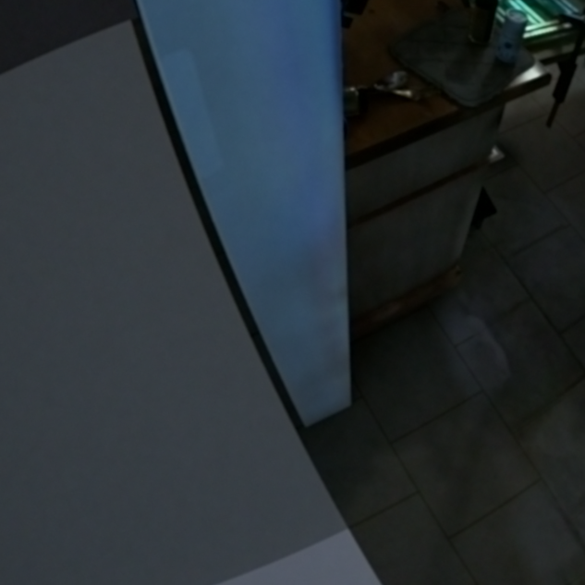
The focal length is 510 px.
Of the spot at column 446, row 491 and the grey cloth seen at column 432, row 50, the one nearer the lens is the grey cloth seen at column 432, row 50.
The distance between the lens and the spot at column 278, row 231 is 55.5cm.
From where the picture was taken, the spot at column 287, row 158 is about 46.0cm away.
